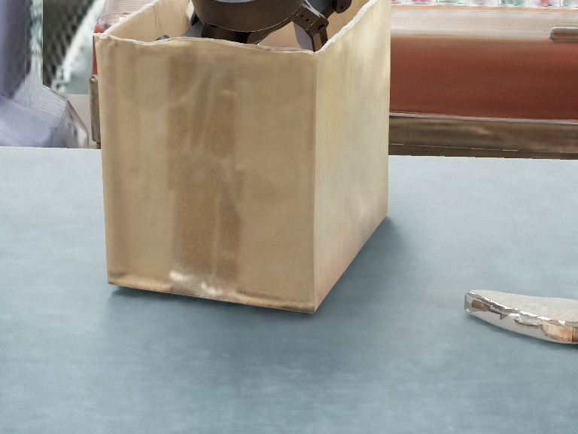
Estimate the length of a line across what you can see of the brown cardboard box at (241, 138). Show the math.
Real size ≈ 15.6 cm
Endpoints: (241, 43), (241, 303)
Apparent size = 303 - 43 = 260 px
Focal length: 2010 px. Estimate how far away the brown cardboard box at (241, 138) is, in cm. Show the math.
Depth = focal length × real size / apparent size = 2010 × 15.6 / 260 = 120.6 cm
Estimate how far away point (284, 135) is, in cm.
115.3
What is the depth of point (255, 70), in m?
1.14
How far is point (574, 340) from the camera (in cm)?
114.1
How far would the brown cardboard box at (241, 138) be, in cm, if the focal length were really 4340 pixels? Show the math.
Depth = focal length × real size / apparent size = 4340 × 15.6 / 260 = 260.4 cm
